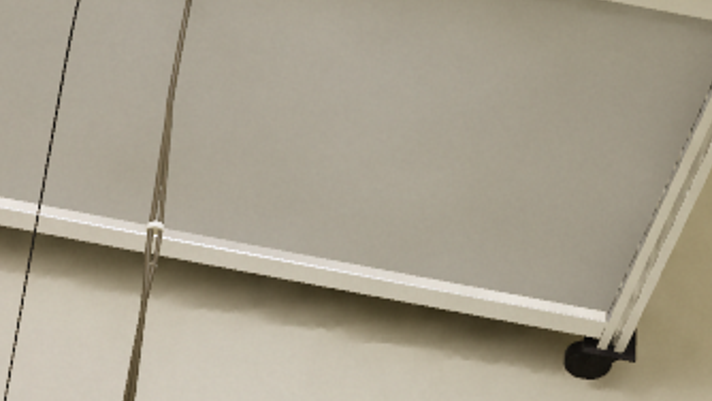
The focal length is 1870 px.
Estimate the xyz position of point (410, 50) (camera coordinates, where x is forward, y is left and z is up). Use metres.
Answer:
(2.322, -0.066, 0.185)

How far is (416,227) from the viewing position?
2.561 m

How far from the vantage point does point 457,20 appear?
2278 millimetres

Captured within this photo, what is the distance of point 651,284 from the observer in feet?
8.441

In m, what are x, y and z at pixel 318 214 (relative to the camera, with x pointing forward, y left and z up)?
(2.562, 0.051, -0.019)

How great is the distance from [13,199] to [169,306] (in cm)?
28.4

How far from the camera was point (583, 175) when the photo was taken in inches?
96.67

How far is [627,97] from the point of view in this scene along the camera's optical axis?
234.5 centimetres

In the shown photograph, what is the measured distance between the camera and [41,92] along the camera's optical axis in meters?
2.440

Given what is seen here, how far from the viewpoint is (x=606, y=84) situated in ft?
7.652

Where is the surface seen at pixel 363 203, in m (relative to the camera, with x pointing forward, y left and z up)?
(2.537, -0.010, -0.004)

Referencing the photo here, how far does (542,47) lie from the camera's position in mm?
2298

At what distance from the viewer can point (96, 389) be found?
2598mm

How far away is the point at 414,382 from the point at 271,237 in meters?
0.307
